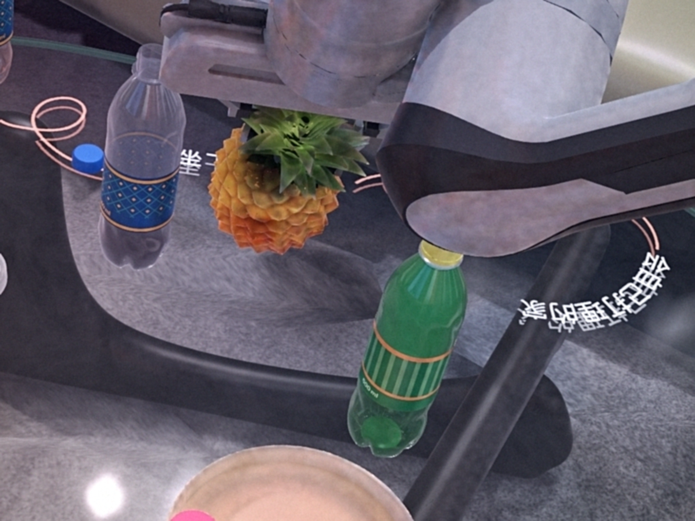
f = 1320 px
Input: The blue bottle cap at (84, 163) vs the green soda bottle at (412, 297): is the first one nearer the camera? Write 1 for yes and 0 for no.
Output: 0
Input: Does the camera see the surface at (558, 209) from a shorter distance than the clear bottle at (154, 166)? Write 1 for yes and 0 for no.
Output: 1
Input: What depth would a depth sensor at the camera report for the surface at (357, 0)? (Unit: centimeters)
Output: 63.8 cm
Input: As seen in the photo, which lies farther from the camera: the surface at (590, 195) or the pineapple at (285, 169)?
Output: the pineapple at (285, 169)
Input: What depth does the camera see the surface at (391, 39) at? (Unit: centimeters)
Output: 67.6 cm
